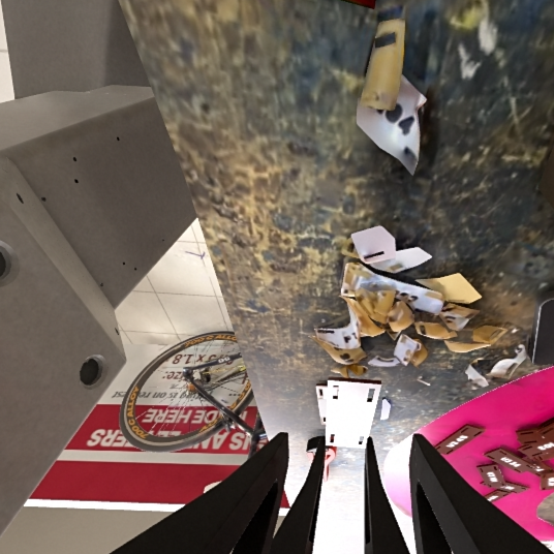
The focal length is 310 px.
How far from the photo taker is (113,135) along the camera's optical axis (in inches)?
18.63

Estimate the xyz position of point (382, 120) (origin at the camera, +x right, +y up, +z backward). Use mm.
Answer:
(59, 75, -163)

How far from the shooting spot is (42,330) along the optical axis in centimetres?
30.0

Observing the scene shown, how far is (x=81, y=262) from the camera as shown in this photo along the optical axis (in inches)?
16.39

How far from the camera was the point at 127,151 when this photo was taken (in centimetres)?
49.5

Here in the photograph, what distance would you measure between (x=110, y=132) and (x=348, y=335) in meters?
0.386

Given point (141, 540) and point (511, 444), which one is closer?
point (141, 540)

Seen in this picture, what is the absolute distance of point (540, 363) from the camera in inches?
8.19

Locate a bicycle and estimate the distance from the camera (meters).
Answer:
(153,442), 1.373 meters

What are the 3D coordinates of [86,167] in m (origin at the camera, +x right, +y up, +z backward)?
(-0.181, 0.103, -0.434)

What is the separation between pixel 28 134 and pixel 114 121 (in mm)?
98

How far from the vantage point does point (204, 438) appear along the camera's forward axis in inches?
50.89

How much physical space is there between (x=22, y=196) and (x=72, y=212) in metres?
0.083

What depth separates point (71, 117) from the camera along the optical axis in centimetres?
46.1

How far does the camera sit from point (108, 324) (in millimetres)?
384

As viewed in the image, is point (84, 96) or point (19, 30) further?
point (19, 30)

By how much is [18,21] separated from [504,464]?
3.702ft

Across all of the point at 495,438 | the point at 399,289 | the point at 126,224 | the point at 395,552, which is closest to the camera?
the point at 395,552
